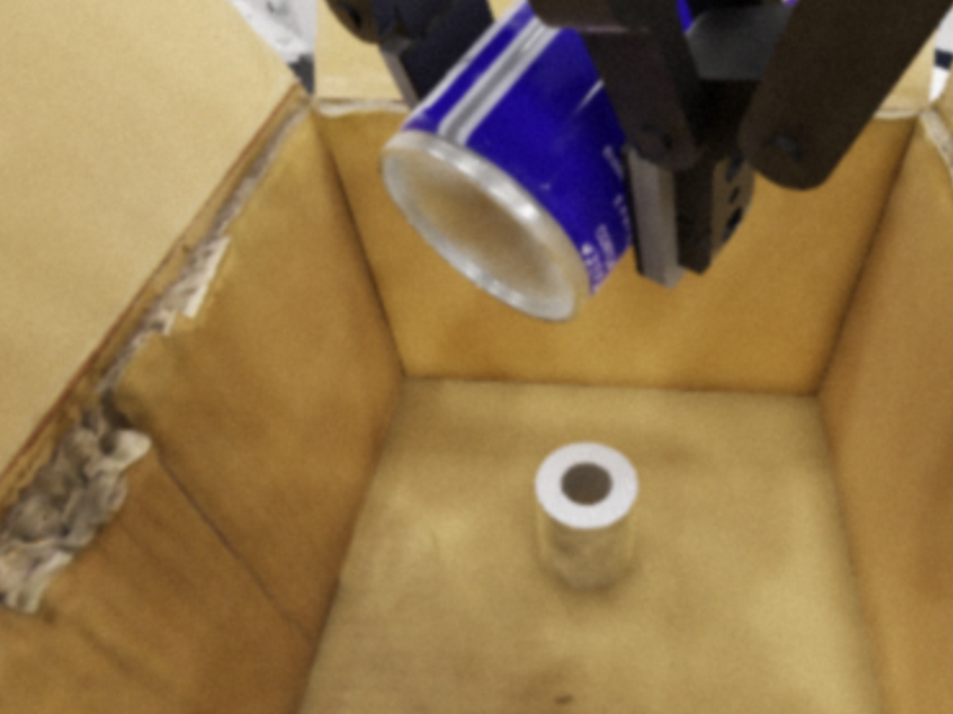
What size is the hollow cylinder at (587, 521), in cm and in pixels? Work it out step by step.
Actual span ≈ 5.9 cm
Edges: (587, 443), (587, 589)
Span in pixels = 589 − 443 = 146 px
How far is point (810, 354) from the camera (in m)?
0.337
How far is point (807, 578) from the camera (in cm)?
29.1
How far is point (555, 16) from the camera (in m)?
0.081
